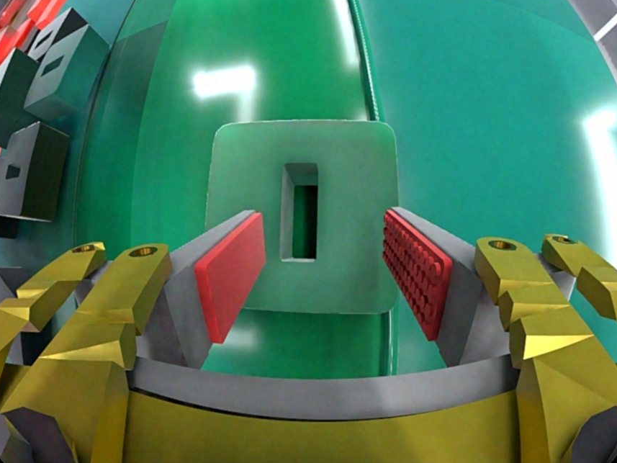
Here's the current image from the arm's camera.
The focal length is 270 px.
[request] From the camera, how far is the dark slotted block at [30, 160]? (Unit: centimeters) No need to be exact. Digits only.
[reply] 16
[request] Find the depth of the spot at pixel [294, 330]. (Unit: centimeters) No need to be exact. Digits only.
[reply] 18
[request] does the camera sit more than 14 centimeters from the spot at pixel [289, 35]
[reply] yes
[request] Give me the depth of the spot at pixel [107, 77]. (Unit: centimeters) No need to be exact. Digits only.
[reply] 22
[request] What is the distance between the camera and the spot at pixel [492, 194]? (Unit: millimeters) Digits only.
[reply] 164
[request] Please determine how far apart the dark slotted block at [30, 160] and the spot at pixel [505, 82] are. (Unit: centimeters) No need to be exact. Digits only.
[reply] 47
